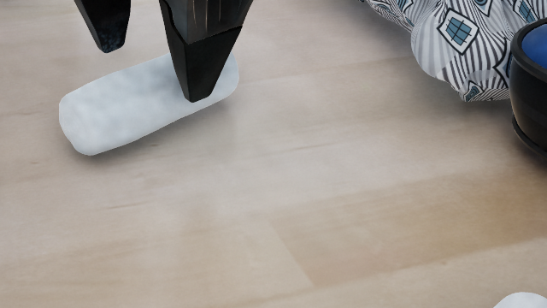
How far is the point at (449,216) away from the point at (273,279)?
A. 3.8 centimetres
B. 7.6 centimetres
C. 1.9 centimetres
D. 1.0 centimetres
B
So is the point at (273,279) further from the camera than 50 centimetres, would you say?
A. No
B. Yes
A
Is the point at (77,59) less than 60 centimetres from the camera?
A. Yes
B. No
A
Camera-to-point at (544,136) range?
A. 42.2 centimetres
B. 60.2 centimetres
A
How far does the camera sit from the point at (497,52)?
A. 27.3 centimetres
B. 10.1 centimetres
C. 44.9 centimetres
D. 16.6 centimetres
C
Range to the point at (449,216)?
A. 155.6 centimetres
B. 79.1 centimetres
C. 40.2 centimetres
C
